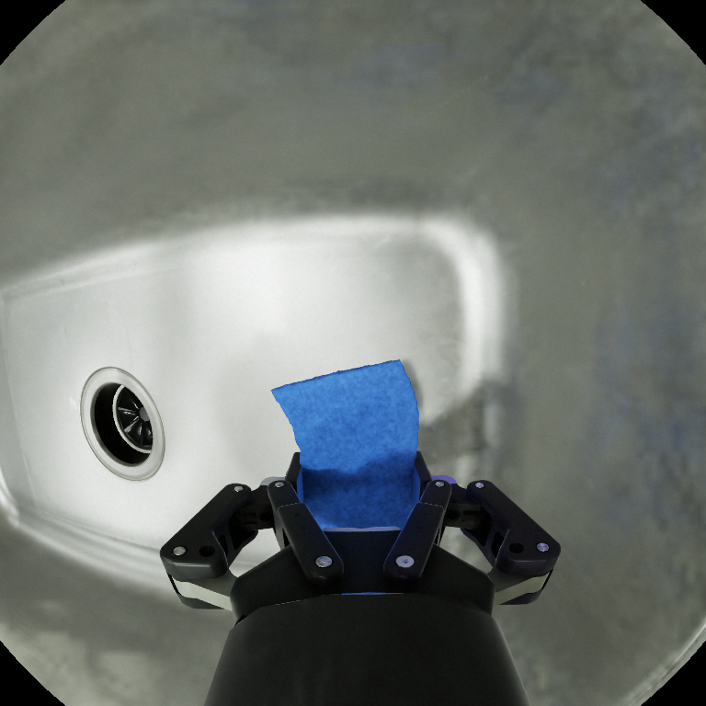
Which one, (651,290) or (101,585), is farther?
(101,585)

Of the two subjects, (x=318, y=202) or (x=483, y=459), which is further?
(x=483, y=459)

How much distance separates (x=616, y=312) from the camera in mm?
118

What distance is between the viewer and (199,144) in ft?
0.437

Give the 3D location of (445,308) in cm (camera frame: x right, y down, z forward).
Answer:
(7.1, -3.4, 23.1)

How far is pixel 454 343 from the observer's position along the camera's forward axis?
0.764ft

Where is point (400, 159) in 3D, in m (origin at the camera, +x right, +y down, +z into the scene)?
(0.030, -0.121, 0.169)

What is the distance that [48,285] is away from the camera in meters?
0.217

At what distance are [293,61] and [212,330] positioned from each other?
0.197m

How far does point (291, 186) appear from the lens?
19.3 cm

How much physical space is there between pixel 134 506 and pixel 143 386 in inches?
5.41

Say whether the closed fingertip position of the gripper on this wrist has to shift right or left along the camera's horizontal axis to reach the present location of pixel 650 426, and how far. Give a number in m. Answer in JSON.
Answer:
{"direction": "right", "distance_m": 0.135}

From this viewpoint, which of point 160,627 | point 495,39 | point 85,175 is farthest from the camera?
point 160,627

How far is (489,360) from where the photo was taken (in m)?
0.227

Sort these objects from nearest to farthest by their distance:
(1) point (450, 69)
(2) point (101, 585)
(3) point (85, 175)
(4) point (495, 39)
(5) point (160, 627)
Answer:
1. (4) point (495, 39)
2. (1) point (450, 69)
3. (3) point (85, 175)
4. (5) point (160, 627)
5. (2) point (101, 585)

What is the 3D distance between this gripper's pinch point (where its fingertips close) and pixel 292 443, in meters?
0.079

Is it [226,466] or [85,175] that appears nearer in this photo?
[85,175]

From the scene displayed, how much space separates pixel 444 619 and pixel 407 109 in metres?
0.188

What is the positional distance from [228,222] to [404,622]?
0.248 m

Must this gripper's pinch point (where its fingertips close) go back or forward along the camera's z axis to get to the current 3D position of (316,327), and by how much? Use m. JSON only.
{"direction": "forward", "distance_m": 0.050}

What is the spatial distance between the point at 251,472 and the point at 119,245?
0.758 ft

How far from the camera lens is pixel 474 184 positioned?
18.2 centimetres

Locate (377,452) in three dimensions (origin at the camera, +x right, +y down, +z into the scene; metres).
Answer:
(0.013, 0.052, 0.157)

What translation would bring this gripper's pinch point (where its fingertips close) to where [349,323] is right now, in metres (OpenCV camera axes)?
(-0.005, -0.090, 0.050)

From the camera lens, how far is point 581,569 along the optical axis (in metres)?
0.123

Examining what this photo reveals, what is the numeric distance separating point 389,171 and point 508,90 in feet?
0.331

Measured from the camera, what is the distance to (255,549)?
0.812ft
